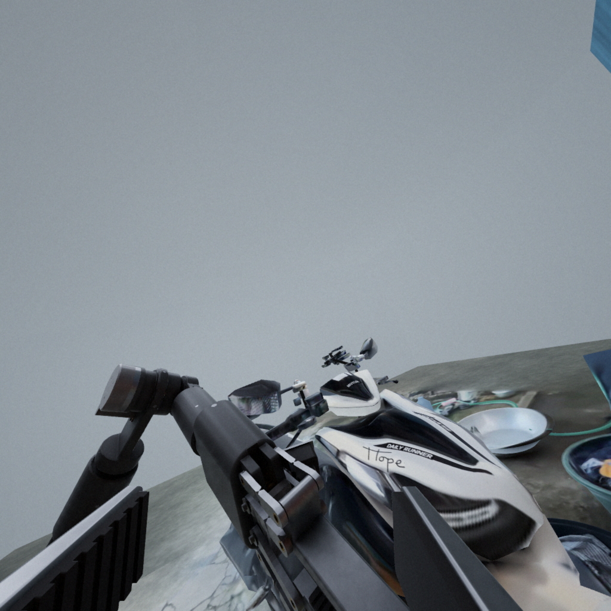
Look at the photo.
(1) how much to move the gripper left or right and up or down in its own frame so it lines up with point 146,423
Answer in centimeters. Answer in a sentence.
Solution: In the tool frame, pointing the fingers straight at point 146,423 calls for a shift of 19.6 centimeters to the left and 5.8 centimeters down.
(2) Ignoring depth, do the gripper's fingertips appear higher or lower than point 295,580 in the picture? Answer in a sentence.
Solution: The gripper's fingertips are higher in the picture.
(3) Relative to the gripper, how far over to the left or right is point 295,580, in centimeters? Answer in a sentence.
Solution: Compared with the fingertips, point 295,580 sits off to the side by 0.3 centimeters to the right.
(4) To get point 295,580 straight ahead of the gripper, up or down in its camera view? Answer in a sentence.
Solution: In the wrist camera image, pointing straight at point 295,580 requires the gripper to move down.
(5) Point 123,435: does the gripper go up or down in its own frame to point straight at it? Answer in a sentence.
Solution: To aim directly at point 123,435, the end effector must shift, in its own frame, down.
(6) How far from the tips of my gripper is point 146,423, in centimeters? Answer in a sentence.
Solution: The distance separating point 146,423 from the fingertips is 32.0 centimeters.
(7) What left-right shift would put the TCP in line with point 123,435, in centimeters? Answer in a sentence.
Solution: The TCP must translate sideways to align with point 123,435, by 23.8 centimeters to the left.
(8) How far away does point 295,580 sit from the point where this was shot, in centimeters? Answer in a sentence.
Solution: The image puts point 295,580 at a depth of 14.6 centimeters.
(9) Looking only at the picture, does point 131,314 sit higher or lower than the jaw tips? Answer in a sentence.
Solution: Point 131,314 is higher in the picture.
